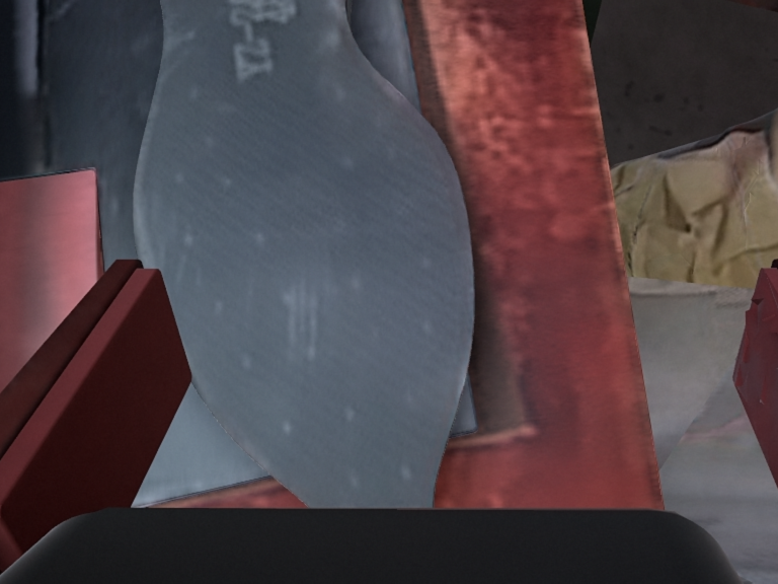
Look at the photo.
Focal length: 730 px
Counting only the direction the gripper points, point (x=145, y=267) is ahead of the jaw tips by 13.8cm.
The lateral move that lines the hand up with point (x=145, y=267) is 12.0cm left.
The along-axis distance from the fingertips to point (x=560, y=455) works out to 10.4cm.
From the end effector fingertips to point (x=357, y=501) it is 15.9cm.
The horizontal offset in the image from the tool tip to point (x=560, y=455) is 3.4cm right.
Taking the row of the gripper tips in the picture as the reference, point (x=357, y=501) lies below it.
